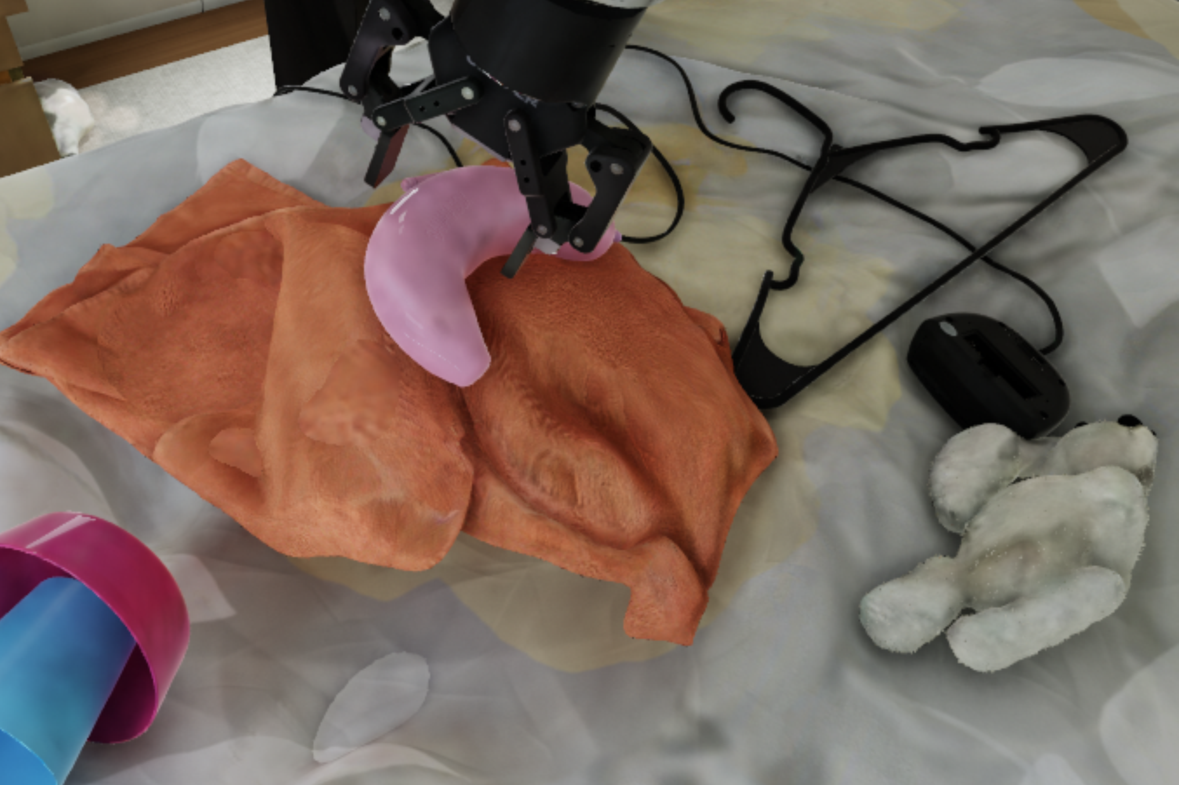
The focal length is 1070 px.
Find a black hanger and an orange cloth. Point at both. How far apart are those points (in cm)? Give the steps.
Black hanger: pixel (781, 376), depth ≈ 67.0 cm
Orange cloth: pixel (230, 333), depth ≈ 67.3 cm
Difference in the image plane ≈ 34.6 cm
Depth difference = 67.3 - 67.0 = 0.3 cm
Distance = √(difference in the image plane² + depth difference²) = √(34.6² + 0.3²) = 34.6 cm
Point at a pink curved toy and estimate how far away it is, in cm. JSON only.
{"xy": [455, 234], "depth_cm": 54.5}
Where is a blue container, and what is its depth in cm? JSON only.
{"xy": [21, 737], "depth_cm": 46.0}
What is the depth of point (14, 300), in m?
0.705
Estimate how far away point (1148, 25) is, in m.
0.921
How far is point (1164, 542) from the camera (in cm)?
62.3
